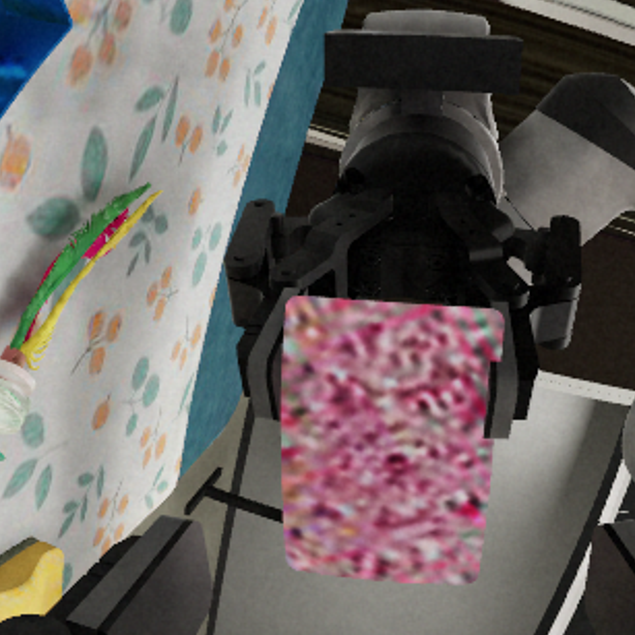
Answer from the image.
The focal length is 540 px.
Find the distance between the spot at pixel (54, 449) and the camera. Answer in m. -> Maybe 0.334 metres.
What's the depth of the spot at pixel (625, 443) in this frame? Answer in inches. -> Roughly 14.4 inches from the viewpoint.
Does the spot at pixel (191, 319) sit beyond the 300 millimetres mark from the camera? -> Yes
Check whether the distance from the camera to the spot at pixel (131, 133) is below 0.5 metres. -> Yes
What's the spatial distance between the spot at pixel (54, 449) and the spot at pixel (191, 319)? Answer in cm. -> I get 22.1 centimetres.
